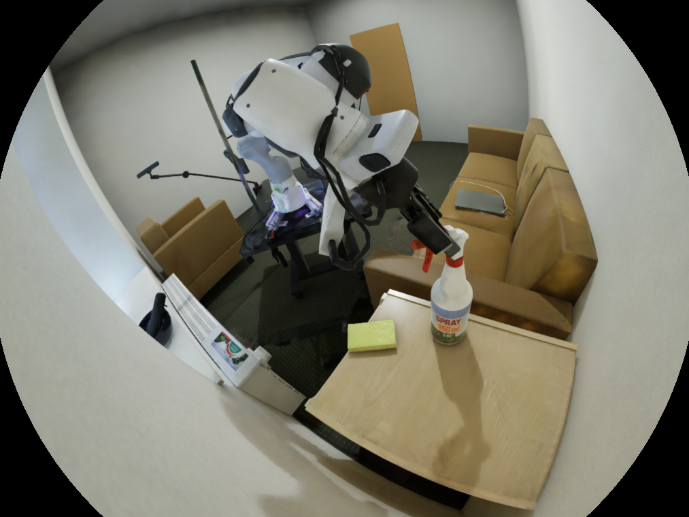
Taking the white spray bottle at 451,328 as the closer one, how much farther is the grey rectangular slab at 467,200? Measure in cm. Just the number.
86.3

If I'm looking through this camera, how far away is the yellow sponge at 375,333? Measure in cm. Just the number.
56.1

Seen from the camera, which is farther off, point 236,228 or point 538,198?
point 236,228

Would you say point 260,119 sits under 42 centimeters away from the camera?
yes

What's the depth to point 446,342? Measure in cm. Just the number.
49.7

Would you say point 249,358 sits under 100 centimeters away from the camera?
yes

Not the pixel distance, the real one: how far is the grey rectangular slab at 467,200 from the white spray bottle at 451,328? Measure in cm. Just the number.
112.4

